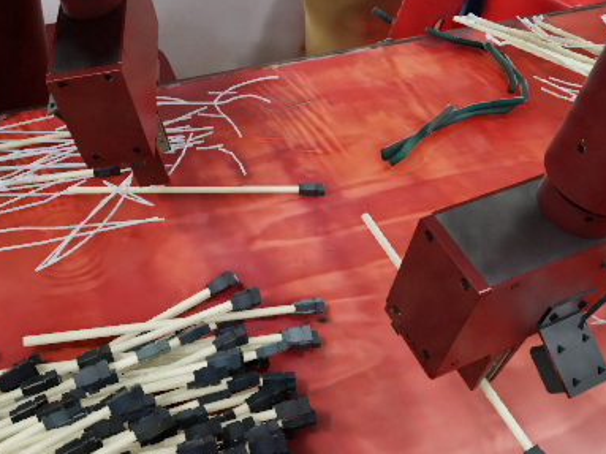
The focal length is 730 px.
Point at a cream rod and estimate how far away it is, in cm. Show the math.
Location: (309, 187)
Edges: (128, 189), (324, 189)
Size in pixels = 324 - 128 = 196 px
True size ≈ 15.6 cm
Distance from the camera = focal length × true size / size in pixels = 730 × 15.6 / 196 = 58.1 cm
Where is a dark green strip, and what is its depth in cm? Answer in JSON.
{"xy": [388, 152], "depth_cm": 62.1}
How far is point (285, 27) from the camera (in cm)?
161.5
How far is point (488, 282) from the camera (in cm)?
28.8
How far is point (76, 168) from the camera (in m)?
0.586
